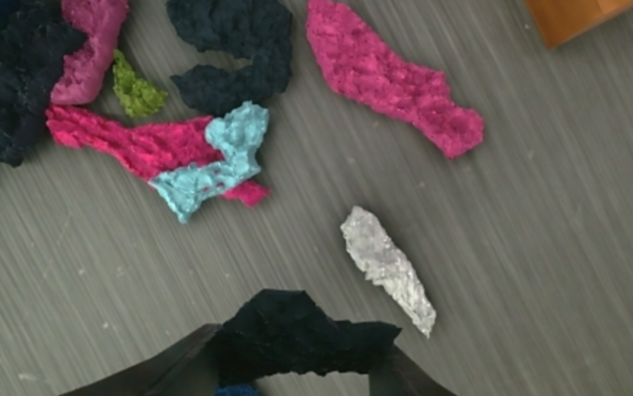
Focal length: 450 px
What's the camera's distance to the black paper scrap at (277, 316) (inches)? Its depth is about 4.6 in.
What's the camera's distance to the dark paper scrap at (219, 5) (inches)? Its depth is about 10.0 in.
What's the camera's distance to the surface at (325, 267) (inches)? Its depth is about 10.3 in.
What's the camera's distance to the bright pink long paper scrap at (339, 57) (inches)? Its depth is about 10.0 in.
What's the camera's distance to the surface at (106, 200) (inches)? Its depth is about 10.1 in.
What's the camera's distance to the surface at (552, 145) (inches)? Its depth is about 10.5 in.
